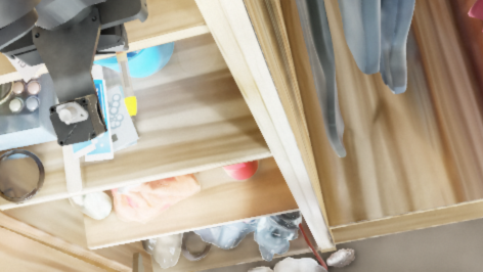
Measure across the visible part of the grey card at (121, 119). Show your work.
Physical size ≈ 8.5 cm
Endpoints: (118, 86), (125, 147)
Apparent size = √((125 − 118)² + (147 − 86)²) = 61 px
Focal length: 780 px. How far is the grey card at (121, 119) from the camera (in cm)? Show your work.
Distance from the camera = focal length × physical size ÷ apparent size = 780 × 8.5 ÷ 61 = 108.7 cm
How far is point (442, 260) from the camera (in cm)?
169.1
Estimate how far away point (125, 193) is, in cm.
125.6
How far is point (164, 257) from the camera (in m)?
1.715
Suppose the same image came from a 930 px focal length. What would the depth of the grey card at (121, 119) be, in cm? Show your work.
Distance from the camera = focal length × physical size ÷ apparent size = 930 × 8.5 ÷ 61 = 129.6 cm
